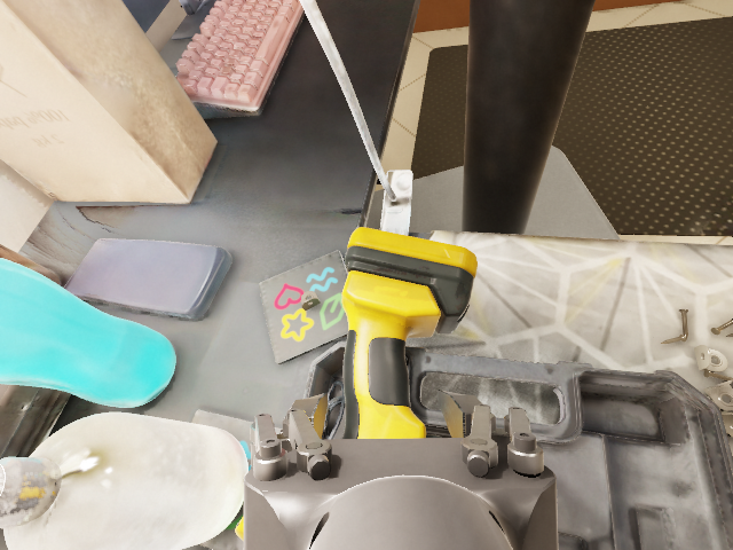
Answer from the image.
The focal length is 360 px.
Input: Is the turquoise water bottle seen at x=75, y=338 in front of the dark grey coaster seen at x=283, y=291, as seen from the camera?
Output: Yes.
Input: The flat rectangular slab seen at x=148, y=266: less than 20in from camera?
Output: Yes.
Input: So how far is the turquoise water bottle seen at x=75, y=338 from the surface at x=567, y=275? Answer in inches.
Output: About 14.5in.
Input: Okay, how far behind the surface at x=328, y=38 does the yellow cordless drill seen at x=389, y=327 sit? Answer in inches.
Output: About 2.1in.
